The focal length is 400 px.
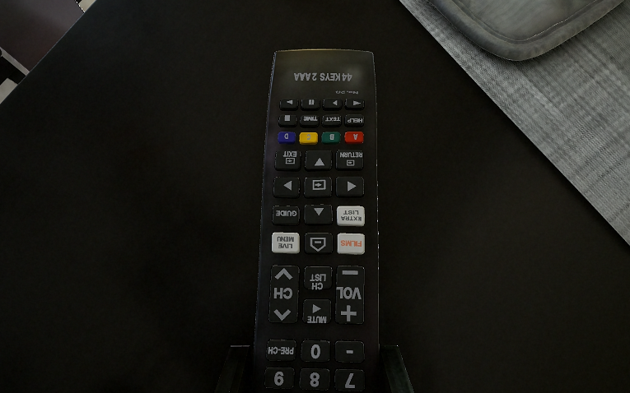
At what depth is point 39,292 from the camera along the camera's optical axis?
0.19 meters

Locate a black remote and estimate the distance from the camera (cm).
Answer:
(332, 292), 14.1 cm

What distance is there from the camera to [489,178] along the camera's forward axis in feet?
0.69

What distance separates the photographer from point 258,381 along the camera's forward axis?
0.439ft

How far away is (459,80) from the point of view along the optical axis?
227 millimetres

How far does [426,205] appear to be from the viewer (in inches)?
8.17

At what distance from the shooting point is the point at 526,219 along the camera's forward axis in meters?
0.21

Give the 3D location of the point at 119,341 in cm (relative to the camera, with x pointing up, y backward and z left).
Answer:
(-6.8, -18.8, 9.2)

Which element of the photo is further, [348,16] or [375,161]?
[348,16]

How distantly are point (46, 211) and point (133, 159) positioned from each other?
5.0cm

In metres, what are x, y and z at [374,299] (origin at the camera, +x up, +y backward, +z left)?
(-0.036, -0.140, -0.021)

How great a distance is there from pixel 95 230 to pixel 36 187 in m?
0.04

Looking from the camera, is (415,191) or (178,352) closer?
(178,352)

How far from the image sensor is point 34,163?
0.21 metres

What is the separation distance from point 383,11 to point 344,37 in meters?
0.03

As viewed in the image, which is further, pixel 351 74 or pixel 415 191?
pixel 415 191

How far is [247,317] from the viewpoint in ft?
0.63

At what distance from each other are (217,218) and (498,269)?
143 millimetres
